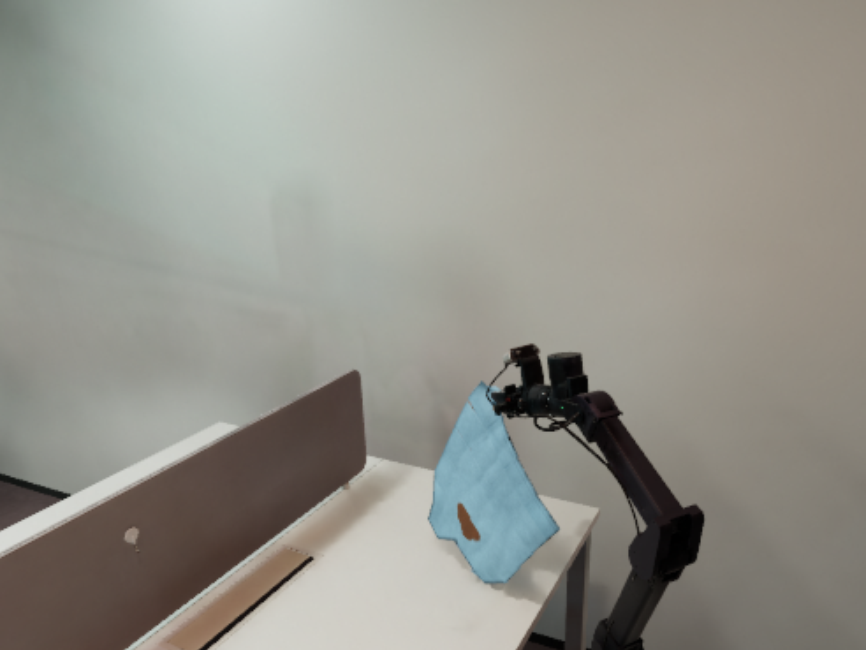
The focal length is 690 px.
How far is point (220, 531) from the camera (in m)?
1.56
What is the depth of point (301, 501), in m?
1.81
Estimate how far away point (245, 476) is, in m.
1.61
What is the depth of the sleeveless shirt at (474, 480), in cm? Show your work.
True span ≈ 33.6 cm
Opposite edges: (453, 428), (514, 574)
Apparent span = √((514 - 453)² + (574 - 428)²) = 158 px
Depth = focal length × true span / apparent span = 690 × 33.6 / 158 = 146.7 cm
